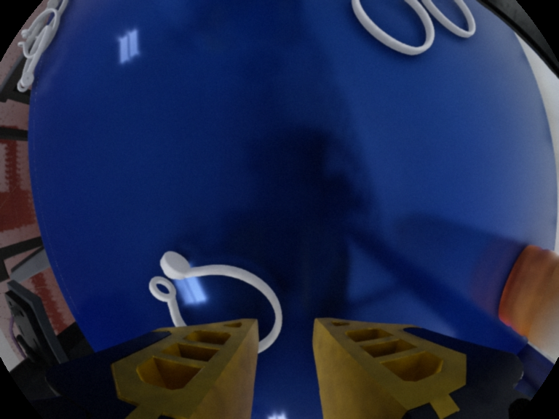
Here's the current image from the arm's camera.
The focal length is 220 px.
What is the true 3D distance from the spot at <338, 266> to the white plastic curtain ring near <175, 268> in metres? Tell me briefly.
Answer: About 0.060 m.
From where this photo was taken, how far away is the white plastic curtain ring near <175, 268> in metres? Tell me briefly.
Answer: I'd estimate 0.068 m.
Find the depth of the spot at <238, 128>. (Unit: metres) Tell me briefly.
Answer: Approximately 0.073 m.
